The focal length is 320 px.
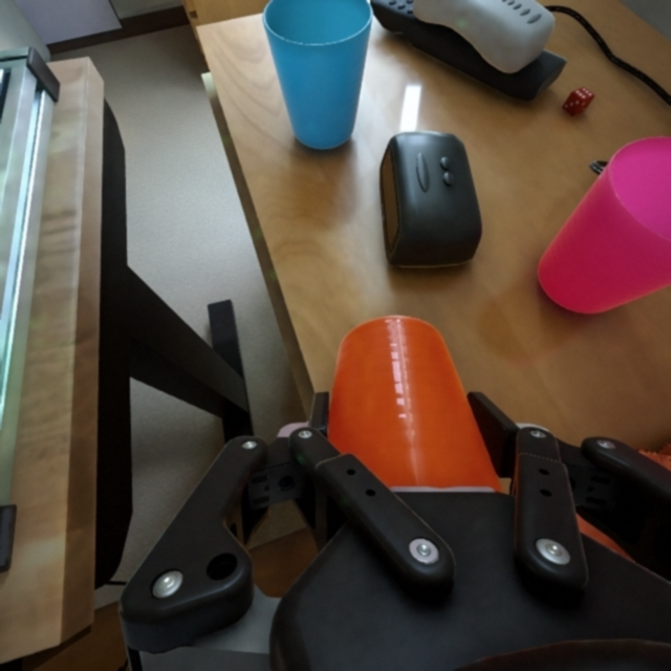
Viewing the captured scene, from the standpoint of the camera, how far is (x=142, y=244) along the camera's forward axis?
1.22m

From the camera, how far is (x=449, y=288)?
0.24 m

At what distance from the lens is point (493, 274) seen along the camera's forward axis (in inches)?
9.48

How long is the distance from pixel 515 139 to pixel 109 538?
48.5cm

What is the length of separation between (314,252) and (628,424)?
0.783 feet

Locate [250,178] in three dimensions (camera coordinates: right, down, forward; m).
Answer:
(-0.075, -0.138, 0.281)

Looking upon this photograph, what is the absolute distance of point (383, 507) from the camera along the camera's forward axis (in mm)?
74

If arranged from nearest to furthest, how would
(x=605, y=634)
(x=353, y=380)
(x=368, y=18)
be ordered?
(x=605, y=634), (x=353, y=380), (x=368, y=18)

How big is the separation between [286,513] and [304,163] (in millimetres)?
856

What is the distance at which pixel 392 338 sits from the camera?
14.7cm

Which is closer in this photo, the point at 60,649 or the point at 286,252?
the point at 286,252

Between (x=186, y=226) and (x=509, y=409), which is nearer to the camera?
(x=509, y=409)

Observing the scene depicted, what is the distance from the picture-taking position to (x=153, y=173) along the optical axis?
53.52 inches

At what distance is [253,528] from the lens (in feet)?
0.33

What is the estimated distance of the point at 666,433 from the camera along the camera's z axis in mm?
197

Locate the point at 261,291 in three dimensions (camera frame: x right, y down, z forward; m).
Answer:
(-0.259, -0.152, 1.120)

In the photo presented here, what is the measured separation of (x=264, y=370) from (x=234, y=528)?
945 millimetres
